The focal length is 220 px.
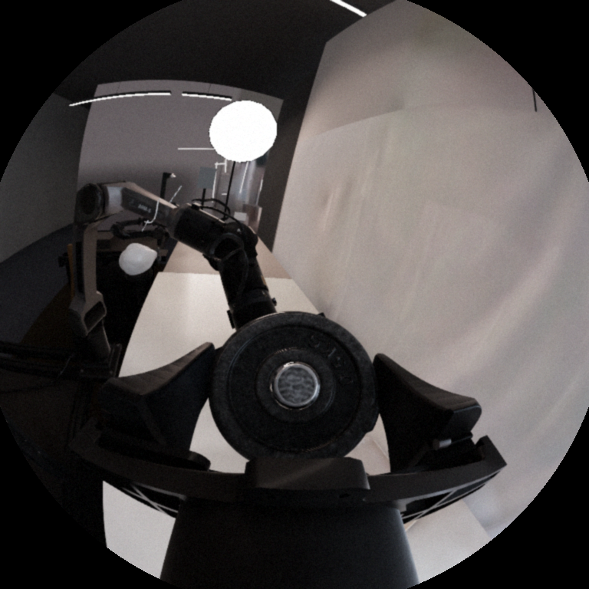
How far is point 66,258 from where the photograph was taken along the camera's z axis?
0.788 meters

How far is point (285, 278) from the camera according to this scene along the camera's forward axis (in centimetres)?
124.5

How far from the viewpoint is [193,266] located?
1.101 m

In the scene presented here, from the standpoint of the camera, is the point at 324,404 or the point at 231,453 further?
the point at 231,453

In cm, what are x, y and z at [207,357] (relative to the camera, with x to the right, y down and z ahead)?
(-4.6, 3.4, 10.6)

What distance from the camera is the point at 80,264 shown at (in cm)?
26.8

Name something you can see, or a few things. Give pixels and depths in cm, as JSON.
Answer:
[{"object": "silver dumbbell bar", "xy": [289, 386], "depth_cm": 9.8}, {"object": "white rounded blob", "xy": [130, 256], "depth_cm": 83.5}]

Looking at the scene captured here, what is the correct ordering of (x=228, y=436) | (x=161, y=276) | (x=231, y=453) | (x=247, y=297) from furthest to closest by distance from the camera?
(x=161, y=276)
(x=231, y=453)
(x=247, y=297)
(x=228, y=436)

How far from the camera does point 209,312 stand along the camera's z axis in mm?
771

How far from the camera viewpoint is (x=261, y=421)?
0.305 ft

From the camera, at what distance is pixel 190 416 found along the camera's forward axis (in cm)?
8.4

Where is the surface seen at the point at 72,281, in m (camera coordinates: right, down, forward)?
(-1.250, -0.076, 0.762)

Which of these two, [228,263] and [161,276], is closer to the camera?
[228,263]

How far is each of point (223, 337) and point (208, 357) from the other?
23.73 inches

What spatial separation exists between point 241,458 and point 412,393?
0.424m

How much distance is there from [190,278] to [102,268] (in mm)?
1042

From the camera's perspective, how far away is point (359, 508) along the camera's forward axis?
2.7 cm

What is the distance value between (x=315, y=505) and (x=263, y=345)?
95mm
